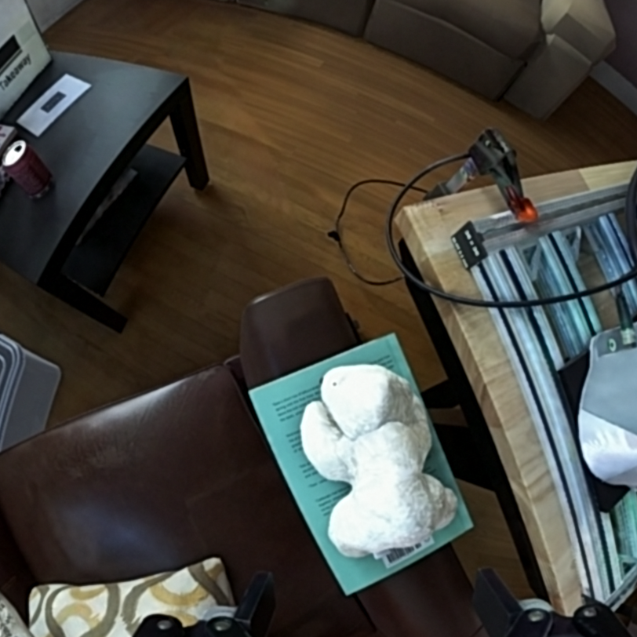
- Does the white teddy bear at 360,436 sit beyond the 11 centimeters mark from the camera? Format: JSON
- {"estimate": true}
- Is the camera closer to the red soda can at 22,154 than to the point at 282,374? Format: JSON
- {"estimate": false}
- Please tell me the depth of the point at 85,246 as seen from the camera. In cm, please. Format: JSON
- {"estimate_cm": 84.0}
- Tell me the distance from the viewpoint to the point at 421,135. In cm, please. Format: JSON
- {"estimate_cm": 129.1}
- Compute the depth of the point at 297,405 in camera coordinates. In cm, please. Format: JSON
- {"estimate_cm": 35.0}
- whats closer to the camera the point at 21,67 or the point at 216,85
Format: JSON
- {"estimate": "point at 21,67"}
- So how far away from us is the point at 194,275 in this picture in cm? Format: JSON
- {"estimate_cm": 106.2}
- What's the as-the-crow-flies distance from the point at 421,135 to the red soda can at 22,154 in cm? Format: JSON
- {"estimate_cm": 131.0}
